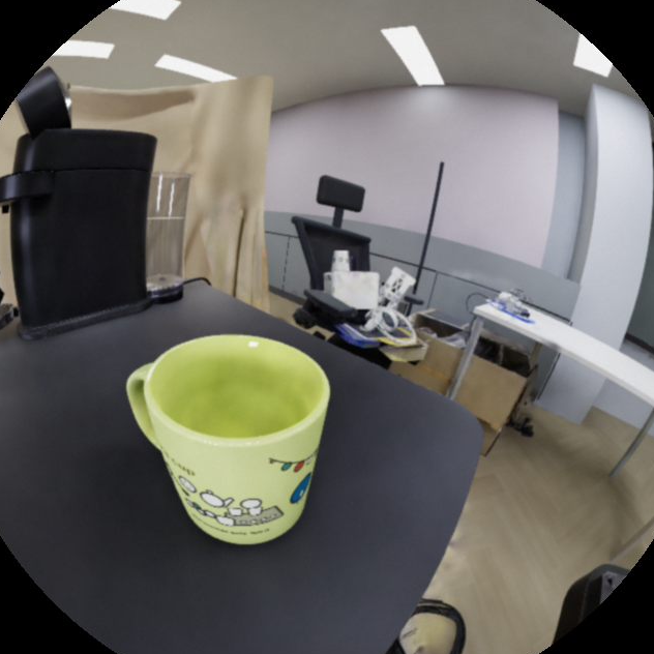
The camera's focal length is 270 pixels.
viewer distance to the spot at [424, 519]: 14.2 cm.
sensor-to-black coffee machine near [58, 230] distance: 21.7 cm.
the yellow green mug near [253, 451] depth (from camera): 8.1 cm.
depth to the spot at [273, 455]: 8.6 cm.
camera-nearest of the spot at [315, 247] and the spot at [183, 410]: The spot at [183, 410].
farther object (the spot at [55, 289] | the spot at [288, 590]): The spot at [55, 289].
the spot at [139, 406] depth (from camera): 13.6 cm.
the black coffee machine near [58, 230] distance from the yellow green mug near [253, 451]: 40.9 cm.
